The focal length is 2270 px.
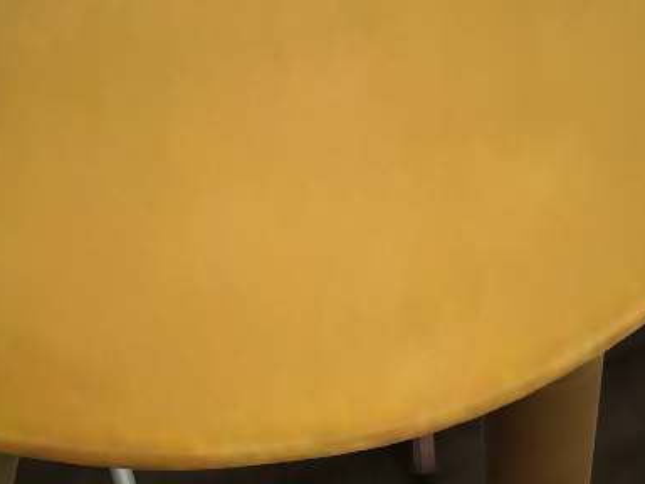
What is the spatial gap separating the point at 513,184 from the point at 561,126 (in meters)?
0.02

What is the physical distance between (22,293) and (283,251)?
74 mm

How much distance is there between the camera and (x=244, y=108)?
0.65m

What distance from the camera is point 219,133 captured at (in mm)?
649

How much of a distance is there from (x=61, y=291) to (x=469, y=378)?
11.3cm

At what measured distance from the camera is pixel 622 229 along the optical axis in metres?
0.64

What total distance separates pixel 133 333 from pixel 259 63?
9.6 cm

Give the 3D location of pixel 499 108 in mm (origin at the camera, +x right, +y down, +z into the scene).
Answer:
(51, -39, 656)

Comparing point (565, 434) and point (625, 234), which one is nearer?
point (625, 234)

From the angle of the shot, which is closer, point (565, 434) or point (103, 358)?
point (103, 358)

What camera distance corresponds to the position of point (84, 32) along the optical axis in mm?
660

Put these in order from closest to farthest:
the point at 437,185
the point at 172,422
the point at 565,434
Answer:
the point at 172,422
the point at 437,185
the point at 565,434

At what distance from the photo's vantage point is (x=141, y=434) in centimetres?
60.0

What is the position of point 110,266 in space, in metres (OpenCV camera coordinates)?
(-0.058, 0.007, 0.623)

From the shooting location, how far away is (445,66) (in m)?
0.66

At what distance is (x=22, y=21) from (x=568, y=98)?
0.16 m

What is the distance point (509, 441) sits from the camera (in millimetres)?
795

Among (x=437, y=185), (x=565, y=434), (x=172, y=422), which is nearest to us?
(x=172, y=422)

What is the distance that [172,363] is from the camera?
612 mm

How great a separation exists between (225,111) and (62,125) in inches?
1.85

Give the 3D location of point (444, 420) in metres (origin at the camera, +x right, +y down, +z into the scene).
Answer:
(0.033, 0.048, 0.614)

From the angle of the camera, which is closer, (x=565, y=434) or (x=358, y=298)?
(x=358, y=298)

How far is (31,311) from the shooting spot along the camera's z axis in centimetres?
61.1
